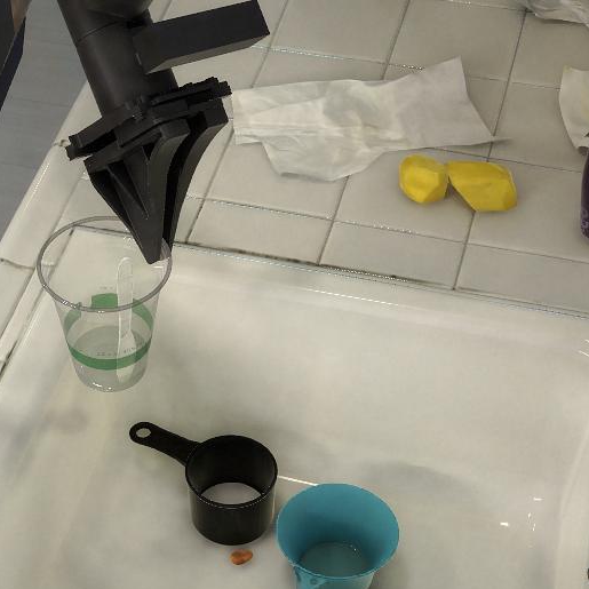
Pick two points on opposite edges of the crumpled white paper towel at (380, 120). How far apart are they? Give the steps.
Physical size ≈ 21.5 cm
Opposite edges: (235, 142), (474, 106)
Size in the image = √((474 - 235)² + (142 - 106)²) = 242 px
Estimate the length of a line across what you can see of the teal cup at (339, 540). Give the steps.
Physical size ≈ 9.4 cm
Opposite edges: (287, 558), (396, 521)
Size in the image = √((396 - 287)² + (558 - 521)²) = 115 px
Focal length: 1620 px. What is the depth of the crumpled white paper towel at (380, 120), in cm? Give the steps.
Distance = focal length × physical size / size in the image = 1620 × 21.5 / 242 = 143.9 cm
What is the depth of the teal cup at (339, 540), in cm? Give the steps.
Distance = focal length × physical size / size in the image = 1620 × 9.4 / 115 = 132.4 cm
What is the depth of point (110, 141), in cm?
114.2
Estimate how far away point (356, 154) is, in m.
1.404
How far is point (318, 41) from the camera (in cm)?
152.4
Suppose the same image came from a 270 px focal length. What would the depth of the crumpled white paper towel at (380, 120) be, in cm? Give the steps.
Distance = focal length × physical size / size in the image = 270 × 21.5 / 242 = 24.0 cm
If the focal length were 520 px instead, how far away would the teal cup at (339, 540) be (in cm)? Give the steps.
Distance = focal length × physical size / size in the image = 520 × 9.4 / 115 = 42.5 cm
